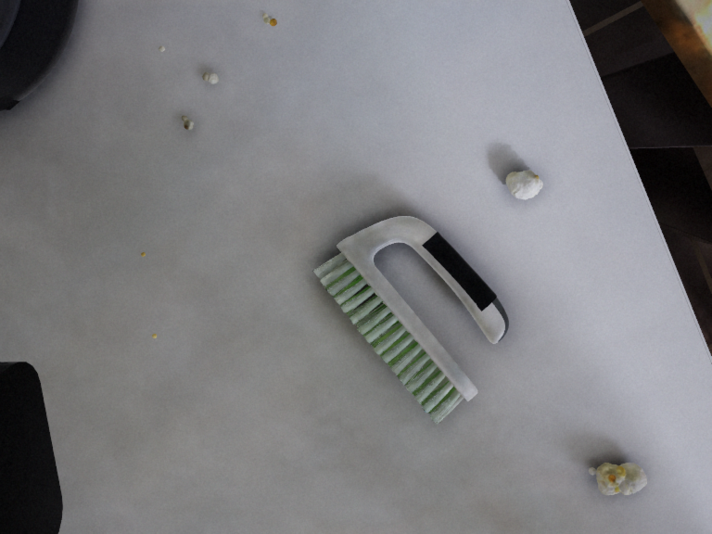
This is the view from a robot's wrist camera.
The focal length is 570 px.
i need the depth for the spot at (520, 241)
31 centimeters
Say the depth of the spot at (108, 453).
34 centimeters
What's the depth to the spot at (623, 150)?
30 centimeters
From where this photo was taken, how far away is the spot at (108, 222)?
32 centimeters
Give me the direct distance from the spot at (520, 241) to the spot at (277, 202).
13 centimeters
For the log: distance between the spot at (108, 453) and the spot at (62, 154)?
18 centimeters
